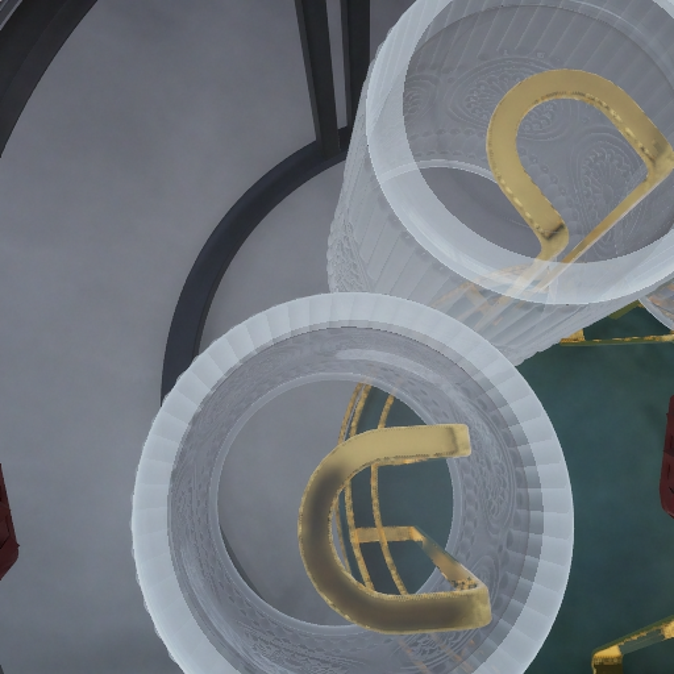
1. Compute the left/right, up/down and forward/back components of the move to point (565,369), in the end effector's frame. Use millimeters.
It's 110 mm to the right, 41 mm down and 171 mm forward in the gripper's frame.
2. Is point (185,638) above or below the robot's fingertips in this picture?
In the picture, point (185,638) is below the robot's fingertips.
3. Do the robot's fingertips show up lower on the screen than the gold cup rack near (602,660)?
No.
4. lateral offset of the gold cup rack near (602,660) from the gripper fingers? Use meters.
Something like 0.095 m to the right.
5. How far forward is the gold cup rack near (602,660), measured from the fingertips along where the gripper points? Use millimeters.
88 mm along the approach axis.
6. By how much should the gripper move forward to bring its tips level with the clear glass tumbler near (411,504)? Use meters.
0.006 m or so.
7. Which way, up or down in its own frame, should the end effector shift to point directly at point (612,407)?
For pointing at point (612,407), the required vertical shift in the end effector's frame is down.
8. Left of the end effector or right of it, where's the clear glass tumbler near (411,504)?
Hmm, right.
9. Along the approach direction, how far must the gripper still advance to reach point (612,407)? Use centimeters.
Something like 16.1 cm.
